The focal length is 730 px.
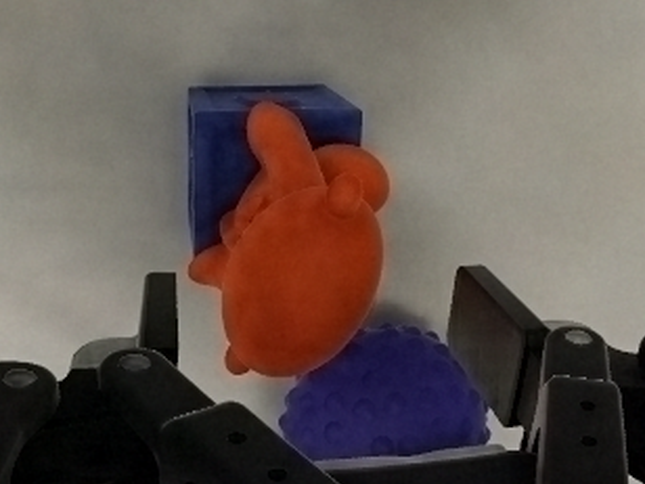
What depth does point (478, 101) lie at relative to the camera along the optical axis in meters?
0.30

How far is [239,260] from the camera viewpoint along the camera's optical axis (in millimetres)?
175

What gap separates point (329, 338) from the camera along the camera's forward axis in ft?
0.56

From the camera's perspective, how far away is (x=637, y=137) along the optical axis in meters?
0.32

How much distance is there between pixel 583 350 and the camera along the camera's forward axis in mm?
126

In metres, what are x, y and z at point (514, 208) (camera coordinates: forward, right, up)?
(0.319, 0.085, 0.013)

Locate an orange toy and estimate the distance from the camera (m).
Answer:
(302, 225), 0.167 m

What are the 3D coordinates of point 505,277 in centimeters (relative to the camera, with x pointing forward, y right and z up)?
(33.1, 8.4, -1.8)

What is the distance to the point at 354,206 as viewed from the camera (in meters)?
0.17

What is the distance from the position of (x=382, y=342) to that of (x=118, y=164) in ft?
0.40

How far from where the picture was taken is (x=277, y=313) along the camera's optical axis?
166mm

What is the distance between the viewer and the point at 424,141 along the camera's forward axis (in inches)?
11.73
